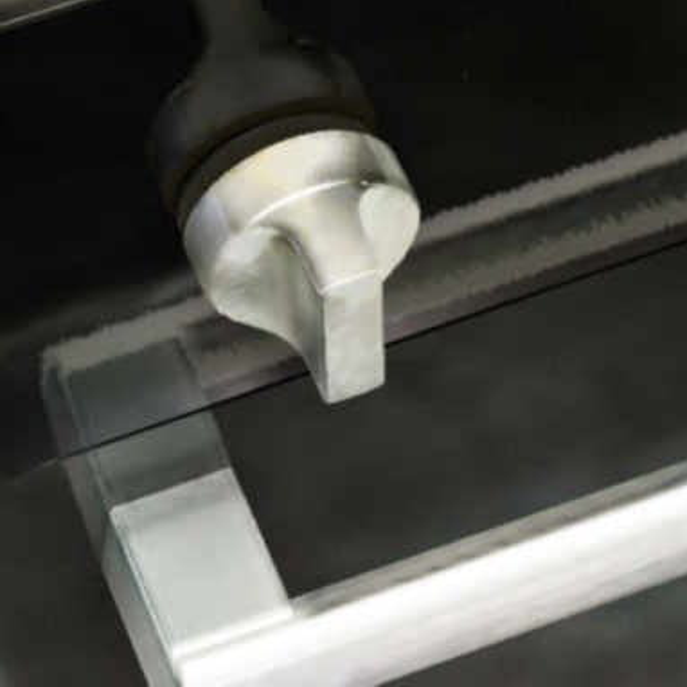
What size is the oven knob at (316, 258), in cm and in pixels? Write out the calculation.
Actual span ≈ 4.7 cm
Endpoints: (252, 129), (379, 384)
Span in pixels = √((379 - 252)² + (384 - 129)²) = 285 px
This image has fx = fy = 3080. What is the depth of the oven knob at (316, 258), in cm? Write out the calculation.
Depth = focal length × actual span / span in pixels = 3080 × 4.7 / 285 = 50.8 cm
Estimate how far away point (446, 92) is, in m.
0.51
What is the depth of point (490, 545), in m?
0.58
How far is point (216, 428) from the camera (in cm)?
56.9
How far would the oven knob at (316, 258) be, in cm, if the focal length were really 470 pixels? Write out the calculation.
Depth = focal length × actual span / span in pixels = 470 × 4.7 / 285 = 7.8 cm
